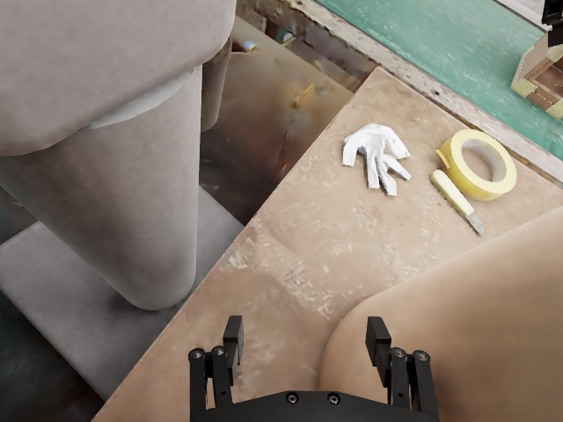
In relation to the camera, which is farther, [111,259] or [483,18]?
[483,18]

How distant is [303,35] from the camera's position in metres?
0.565

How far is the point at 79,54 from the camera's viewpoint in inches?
5.00

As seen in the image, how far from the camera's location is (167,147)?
21.8 cm

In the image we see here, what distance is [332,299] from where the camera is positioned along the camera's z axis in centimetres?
34.1

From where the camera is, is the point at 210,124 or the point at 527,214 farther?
the point at 210,124

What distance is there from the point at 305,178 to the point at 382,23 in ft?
1.289

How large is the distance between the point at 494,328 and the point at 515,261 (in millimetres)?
34

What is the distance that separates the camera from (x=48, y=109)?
13.4cm

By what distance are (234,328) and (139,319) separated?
0.630 metres

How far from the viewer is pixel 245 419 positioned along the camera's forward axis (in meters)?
0.111

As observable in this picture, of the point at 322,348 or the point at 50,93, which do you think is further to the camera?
the point at 322,348

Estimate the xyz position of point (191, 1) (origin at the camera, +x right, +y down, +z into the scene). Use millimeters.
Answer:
(-44, -102, 152)

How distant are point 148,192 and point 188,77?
9.7cm

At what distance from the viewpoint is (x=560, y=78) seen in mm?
623

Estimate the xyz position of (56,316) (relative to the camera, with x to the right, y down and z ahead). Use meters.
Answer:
(-0.470, 0.222, 0.657)

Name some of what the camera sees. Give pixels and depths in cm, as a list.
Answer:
- utility knife (465, 206): 43.5 cm
- white glove (385, 152): 43.3 cm

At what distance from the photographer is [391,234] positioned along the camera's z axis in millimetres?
396
